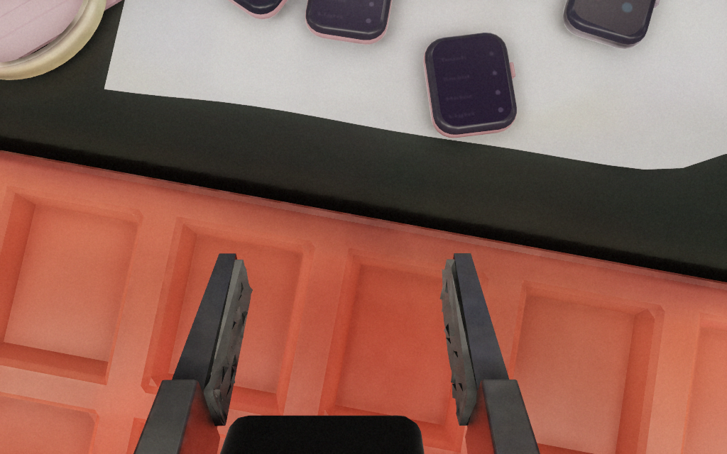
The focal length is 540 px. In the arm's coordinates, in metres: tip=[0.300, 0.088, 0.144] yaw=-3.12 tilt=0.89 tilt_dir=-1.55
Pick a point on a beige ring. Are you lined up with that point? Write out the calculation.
Beige ring: pixel (58, 51)
Spot straight below the gripper: (352, 283)
Error right in the image ≈ -0.132 m
Error up in the image ≈ 0.104 m
Image right, in the arm's axes = (cos(yaw), sin(yaw)) = (cos(-3.12), sin(-3.12)) = (-1.000, -0.022)
Image up, in the arm's axes = (-sin(yaw), cos(yaw)) = (0.022, -1.000)
Move = error right * image right + error up * image up = -0.132 * (-1.000, -0.022) + 0.104 * (0.022, -1.000) = (0.134, -0.101) m
Target = tip + move = (0.300, 0.088) + (0.134, -0.101) = (0.434, -0.013) m
Distance to move = sqrt(0.134^2 + (-0.101)^2) = 0.168 m
Lined up (within 0.02 m)? 0.168 >= 0.02, so no
